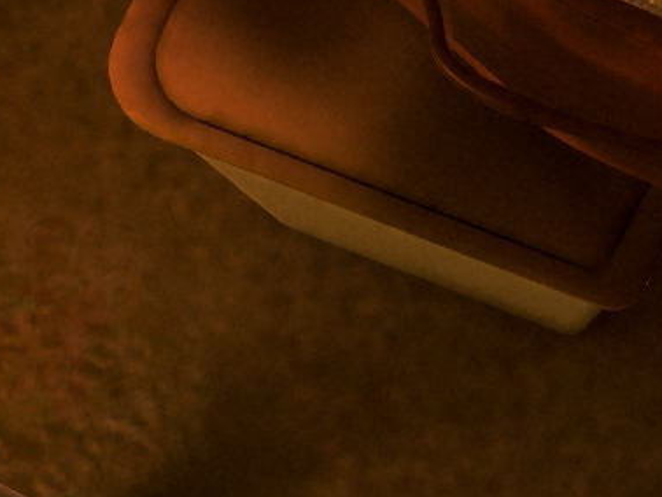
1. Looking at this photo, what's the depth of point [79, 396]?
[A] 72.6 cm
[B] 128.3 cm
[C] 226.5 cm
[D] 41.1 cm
B
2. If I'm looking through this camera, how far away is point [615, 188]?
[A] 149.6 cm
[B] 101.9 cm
B
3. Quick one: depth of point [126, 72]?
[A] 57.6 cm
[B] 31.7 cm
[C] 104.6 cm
C
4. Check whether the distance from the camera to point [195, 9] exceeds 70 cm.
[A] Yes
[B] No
A
